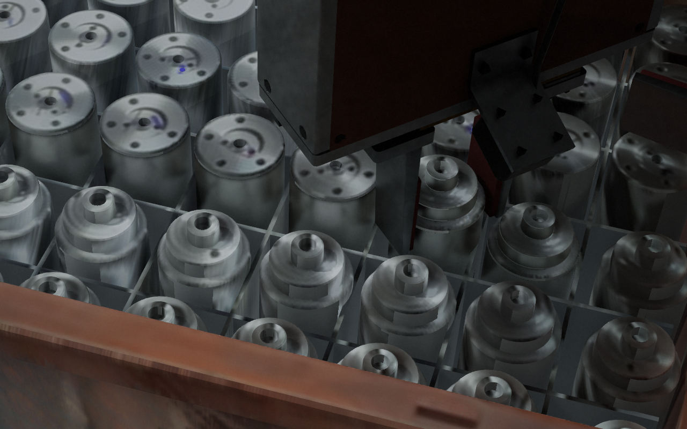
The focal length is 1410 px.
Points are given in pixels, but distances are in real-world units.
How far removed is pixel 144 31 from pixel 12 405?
20.7 centimetres

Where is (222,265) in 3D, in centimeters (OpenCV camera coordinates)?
(-4.9, 2.1, 57.4)

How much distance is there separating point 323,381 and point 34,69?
26.2 cm

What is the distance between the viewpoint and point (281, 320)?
552 millimetres

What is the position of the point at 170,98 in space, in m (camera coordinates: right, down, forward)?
(-0.076, -0.051, 0.623)

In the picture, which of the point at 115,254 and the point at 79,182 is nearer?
the point at 115,254

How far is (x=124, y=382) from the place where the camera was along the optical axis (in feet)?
1.618

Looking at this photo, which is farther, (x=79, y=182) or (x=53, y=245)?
(x=79, y=182)

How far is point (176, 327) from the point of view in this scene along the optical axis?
49.2cm

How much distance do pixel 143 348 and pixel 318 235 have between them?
0.119m

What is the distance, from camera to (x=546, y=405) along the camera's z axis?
549 millimetres

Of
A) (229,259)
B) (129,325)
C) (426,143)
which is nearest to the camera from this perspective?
(129,325)

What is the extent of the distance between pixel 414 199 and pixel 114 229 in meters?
0.124

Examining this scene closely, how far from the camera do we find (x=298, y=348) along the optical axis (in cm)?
54.3

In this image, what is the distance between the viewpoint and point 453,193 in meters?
0.581

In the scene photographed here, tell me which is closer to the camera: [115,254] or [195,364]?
[195,364]

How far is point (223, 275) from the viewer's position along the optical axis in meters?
0.577

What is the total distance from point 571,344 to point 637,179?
75 millimetres

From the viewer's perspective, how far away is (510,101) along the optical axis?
51.0 centimetres

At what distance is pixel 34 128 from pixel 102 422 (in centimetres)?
13.7

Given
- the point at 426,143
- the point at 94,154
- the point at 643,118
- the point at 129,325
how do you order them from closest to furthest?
the point at 643,118 → the point at 129,325 → the point at 426,143 → the point at 94,154

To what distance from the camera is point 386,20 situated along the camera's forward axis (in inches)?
18.22

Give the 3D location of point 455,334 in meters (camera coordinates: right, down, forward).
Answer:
(0.048, 0.051, 0.602)
